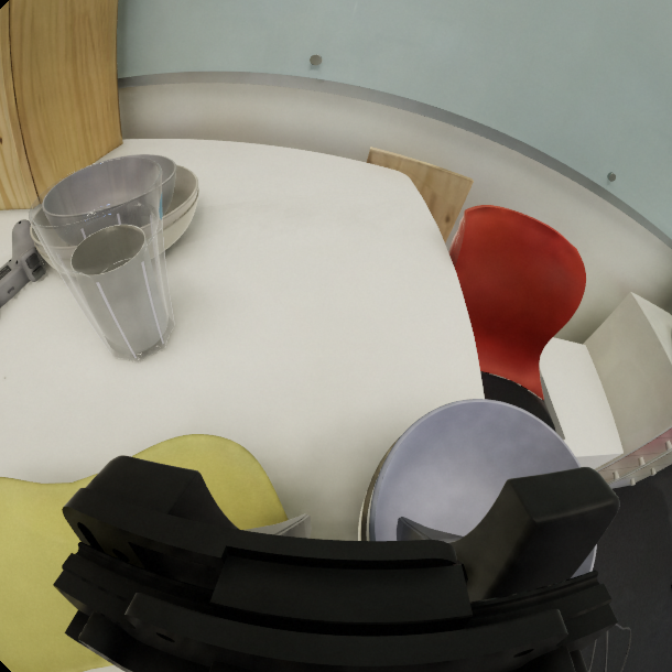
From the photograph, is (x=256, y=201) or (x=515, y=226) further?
(x=515, y=226)

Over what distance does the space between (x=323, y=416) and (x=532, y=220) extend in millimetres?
491

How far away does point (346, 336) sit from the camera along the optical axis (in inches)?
11.95

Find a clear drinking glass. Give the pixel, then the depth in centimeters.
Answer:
(101,241), 14.4 centimeters

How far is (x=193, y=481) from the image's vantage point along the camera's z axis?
0.150 feet

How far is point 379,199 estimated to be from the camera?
1.649 ft

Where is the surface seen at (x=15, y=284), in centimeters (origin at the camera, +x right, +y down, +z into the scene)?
(-37.4, -5.9, 24.5)

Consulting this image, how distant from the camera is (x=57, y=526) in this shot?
10.3 centimetres

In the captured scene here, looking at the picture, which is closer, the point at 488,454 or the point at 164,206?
the point at 488,454

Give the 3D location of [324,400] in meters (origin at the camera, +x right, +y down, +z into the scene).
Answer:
(-0.009, 0.052, 0.257)

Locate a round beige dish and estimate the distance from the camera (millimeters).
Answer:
(180, 227), 312 millimeters

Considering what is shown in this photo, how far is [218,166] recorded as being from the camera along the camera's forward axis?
1.632 ft

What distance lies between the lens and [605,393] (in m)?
0.75

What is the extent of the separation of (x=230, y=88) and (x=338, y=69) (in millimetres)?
243

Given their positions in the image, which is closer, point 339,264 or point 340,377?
point 340,377

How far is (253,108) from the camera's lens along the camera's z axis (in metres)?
0.58

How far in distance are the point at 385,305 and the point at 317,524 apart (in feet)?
0.74

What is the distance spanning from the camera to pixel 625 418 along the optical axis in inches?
25.68

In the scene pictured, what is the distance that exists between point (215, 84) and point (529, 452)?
82.6 cm
